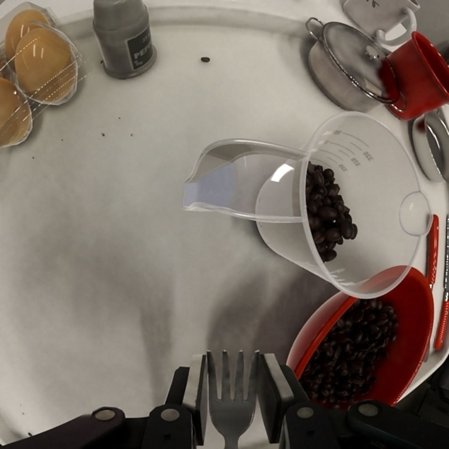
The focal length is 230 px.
The distance from the fingertips to the small steel pot at (348, 99) is 22 cm.
The lateral and vertical move bringing the gripper in line with the grey shaker at (124, 59) is 8 cm to the left and 19 cm up.
The forward offset of the clear measuring cup at (370, 224) from the gripper's fingertips along the approach axis is 3 cm.
The lateral correction needed for the clear measuring cup at (370, 224) is to the right.
The range from the camera to the grey shaker at (124, 59) is 12 cm.
